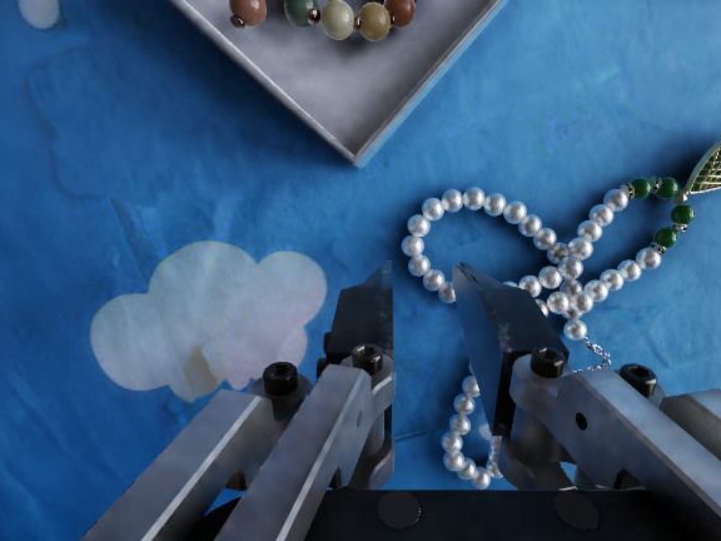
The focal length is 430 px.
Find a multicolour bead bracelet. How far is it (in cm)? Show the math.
Pixel: (368, 16)
Opposite edges: (289, 20), (411, 20)
Span in pixels = 411 - 289 = 122 px
True span ≈ 3.8 cm
Depth = focal length · true span / span in pixels = 430 · 3.8 / 122 = 13.4 cm
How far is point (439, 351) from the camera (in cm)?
16.8
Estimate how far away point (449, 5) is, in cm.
14.5
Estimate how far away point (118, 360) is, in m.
0.166
